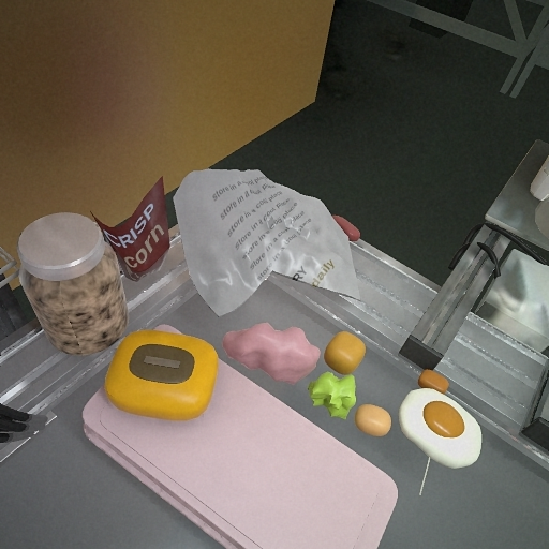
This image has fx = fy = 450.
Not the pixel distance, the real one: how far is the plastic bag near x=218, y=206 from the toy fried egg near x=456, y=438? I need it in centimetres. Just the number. 24.6
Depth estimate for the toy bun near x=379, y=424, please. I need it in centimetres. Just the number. 31.6
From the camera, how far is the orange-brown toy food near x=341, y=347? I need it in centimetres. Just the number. 34.3
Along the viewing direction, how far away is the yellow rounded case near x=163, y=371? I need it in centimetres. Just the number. 28.0
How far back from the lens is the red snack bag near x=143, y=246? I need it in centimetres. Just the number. 36.7
